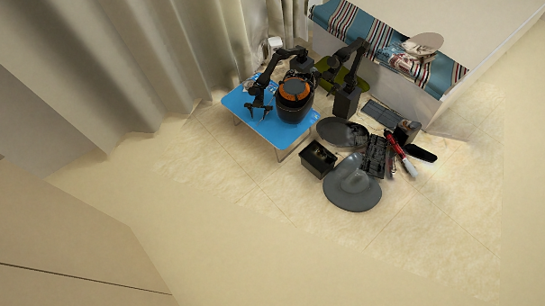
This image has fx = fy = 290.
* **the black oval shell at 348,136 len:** 0.4 m
